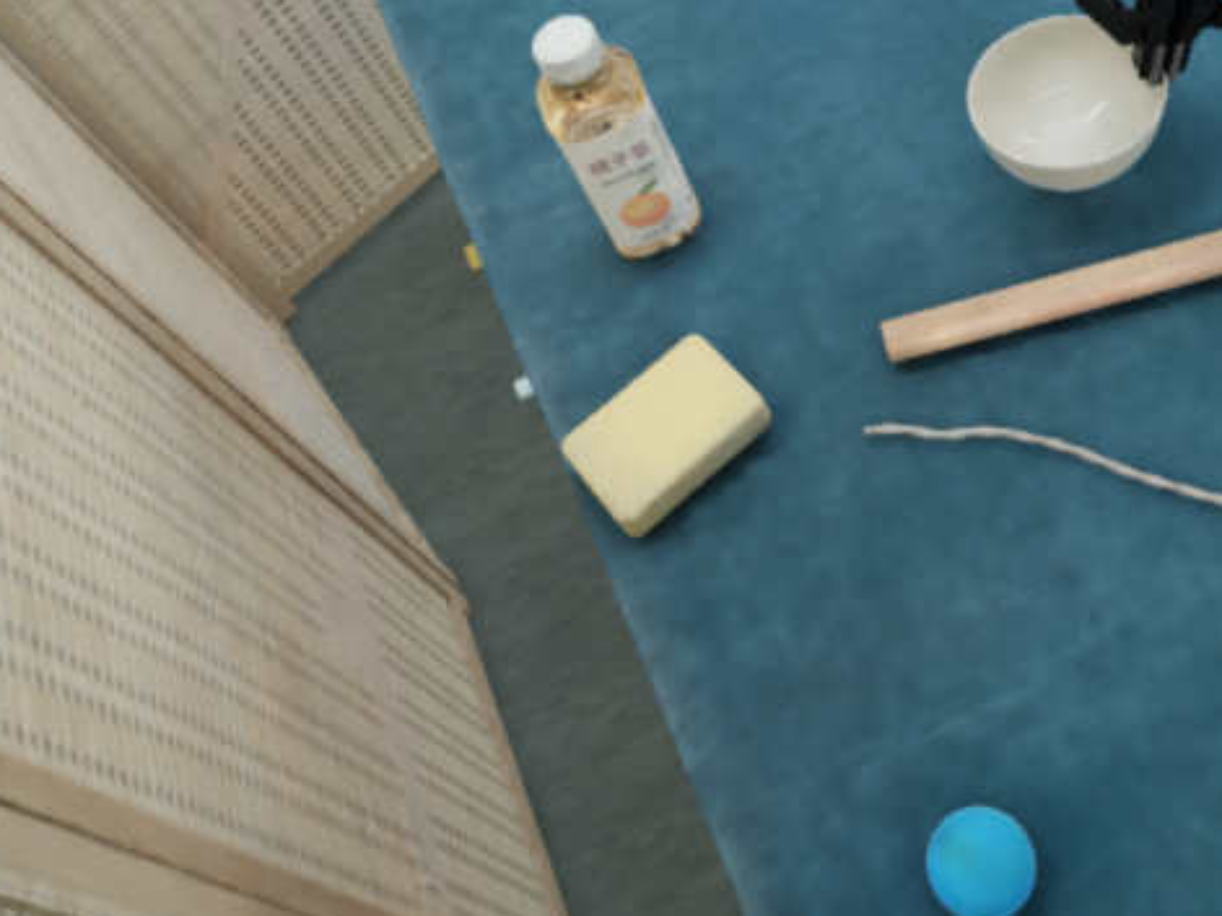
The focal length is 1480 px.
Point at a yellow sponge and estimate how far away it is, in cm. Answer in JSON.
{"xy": [668, 421], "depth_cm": 87.3}
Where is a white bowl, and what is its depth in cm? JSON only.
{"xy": [1046, 107], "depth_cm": 94.8}
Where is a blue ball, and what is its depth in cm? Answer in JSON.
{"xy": [989, 857], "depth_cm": 68.1}
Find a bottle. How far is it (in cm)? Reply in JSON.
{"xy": [613, 146], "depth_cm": 89.9}
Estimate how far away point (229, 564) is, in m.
1.118
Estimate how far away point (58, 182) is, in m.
1.314
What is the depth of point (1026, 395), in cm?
86.2
